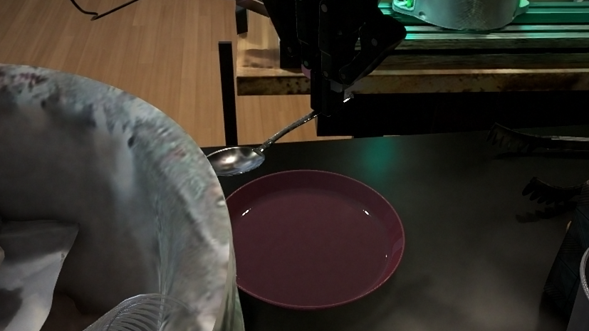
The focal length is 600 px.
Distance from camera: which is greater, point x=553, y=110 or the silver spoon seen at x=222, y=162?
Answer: point x=553, y=110
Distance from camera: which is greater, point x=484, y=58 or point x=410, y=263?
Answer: point x=484, y=58
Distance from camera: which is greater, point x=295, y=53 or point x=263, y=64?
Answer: point x=263, y=64
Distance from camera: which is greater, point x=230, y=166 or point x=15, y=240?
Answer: point x=230, y=166
